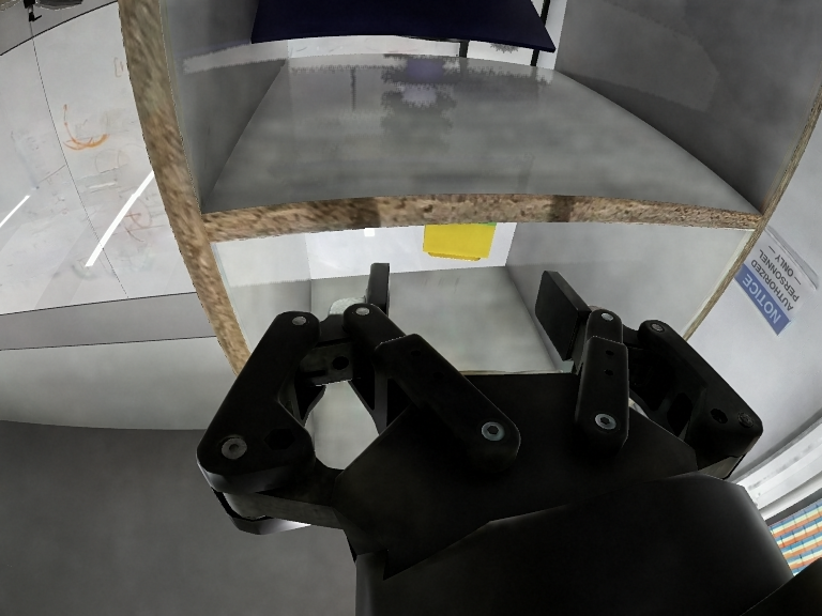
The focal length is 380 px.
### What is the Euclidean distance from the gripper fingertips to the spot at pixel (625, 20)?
about 29.1cm

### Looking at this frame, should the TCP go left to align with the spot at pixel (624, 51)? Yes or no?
no

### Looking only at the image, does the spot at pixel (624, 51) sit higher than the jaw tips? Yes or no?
yes

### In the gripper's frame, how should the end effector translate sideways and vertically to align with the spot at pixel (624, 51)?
16.7cm right / 14.1cm up

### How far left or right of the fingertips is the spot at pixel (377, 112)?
3.8cm left

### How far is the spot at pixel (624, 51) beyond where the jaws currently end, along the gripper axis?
about 16.5cm

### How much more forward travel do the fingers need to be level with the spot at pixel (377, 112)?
about 6.0cm

